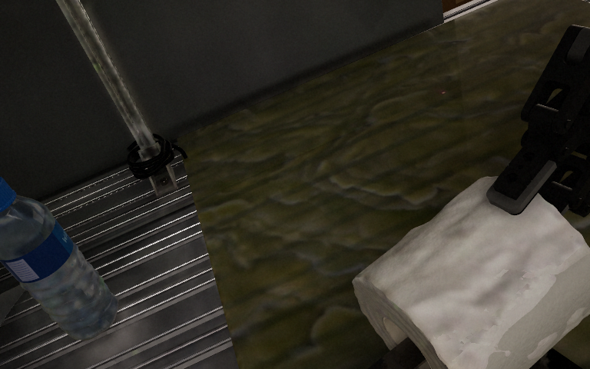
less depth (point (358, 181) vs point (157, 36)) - Point (358, 181).
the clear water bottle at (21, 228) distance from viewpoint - 44.7 cm.
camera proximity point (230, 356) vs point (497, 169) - Point (230, 356).
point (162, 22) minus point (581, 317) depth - 38.2 cm.
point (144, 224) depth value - 65.1 cm.
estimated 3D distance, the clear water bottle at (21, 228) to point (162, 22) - 35.1 cm.
